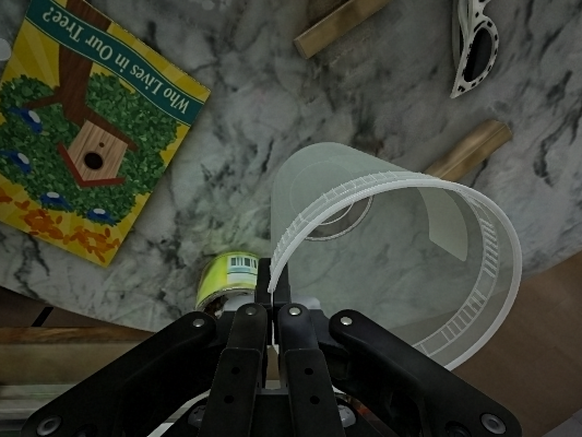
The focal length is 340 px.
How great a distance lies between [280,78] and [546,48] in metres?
0.233

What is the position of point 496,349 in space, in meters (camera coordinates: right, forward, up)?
(0.954, 1.642, -0.610)

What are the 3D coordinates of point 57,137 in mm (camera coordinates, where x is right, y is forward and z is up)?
(-189, 266, 66)

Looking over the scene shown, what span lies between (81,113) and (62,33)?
2.18 inches

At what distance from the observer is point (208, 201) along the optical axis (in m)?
0.318

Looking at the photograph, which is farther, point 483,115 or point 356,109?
point 483,115

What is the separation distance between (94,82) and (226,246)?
0.591 feet

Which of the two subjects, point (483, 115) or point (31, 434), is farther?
point (483, 115)

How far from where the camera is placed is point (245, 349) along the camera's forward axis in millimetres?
104

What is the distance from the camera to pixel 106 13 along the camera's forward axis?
0.243m

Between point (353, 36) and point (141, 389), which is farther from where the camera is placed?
point (353, 36)

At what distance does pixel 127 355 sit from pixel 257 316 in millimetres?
43

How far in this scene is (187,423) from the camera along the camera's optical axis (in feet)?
0.288

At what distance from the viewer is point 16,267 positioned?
316mm

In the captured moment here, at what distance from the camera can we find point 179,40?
0.846 ft

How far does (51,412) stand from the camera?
86 mm

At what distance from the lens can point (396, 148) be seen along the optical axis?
324 mm
